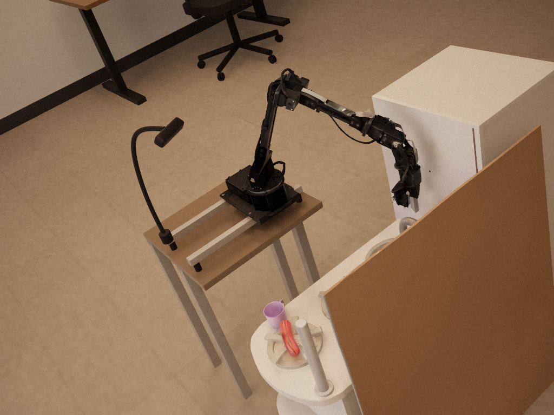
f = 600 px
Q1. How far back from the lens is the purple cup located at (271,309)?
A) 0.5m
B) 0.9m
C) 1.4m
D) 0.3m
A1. C

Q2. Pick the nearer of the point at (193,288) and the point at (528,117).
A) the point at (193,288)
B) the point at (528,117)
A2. B

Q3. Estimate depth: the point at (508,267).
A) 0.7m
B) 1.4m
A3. B

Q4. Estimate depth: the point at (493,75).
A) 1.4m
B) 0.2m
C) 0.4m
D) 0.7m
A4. A

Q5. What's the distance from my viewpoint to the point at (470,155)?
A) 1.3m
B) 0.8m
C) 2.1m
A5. A

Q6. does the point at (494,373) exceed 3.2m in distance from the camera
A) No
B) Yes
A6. A

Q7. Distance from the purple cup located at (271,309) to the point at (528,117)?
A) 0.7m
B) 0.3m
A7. A

